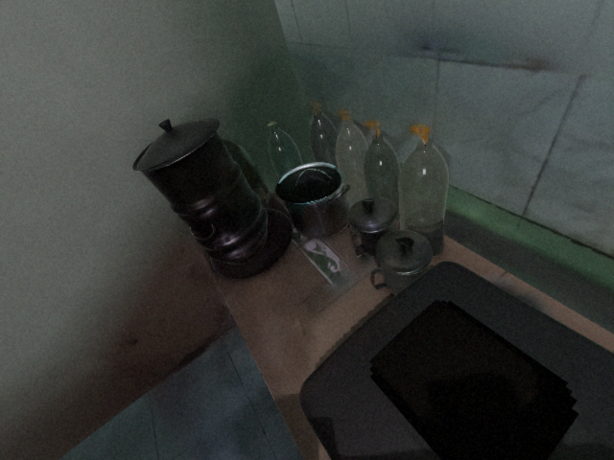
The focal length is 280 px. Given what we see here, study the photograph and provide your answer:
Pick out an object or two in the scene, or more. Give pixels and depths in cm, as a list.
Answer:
- large translucent bottle (423, 174): 54.1 cm
- large steel pot (314, 222): 78.6 cm
- tall steel steamer (218, 191): 65.9 cm

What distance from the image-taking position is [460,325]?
0.521 m

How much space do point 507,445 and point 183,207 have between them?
29.01 inches

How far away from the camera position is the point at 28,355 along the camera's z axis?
2.829ft

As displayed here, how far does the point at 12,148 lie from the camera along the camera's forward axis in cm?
60.4

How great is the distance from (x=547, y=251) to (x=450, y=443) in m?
0.372

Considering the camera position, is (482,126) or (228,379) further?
(228,379)

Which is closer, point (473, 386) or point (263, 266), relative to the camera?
point (473, 386)

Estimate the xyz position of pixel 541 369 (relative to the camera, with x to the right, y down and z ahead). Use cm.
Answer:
(37.8, 22.5, 44.6)

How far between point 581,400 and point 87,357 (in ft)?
4.318

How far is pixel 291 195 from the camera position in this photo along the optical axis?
2.500 ft

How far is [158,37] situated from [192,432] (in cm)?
132.9

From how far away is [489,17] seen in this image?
0.370 meters

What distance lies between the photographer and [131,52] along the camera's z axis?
0.629m

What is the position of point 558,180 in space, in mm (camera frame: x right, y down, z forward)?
(382, -75, 420)

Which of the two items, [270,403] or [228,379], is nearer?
[270,403]

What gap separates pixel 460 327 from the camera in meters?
0.519

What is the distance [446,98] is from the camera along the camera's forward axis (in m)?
0.491
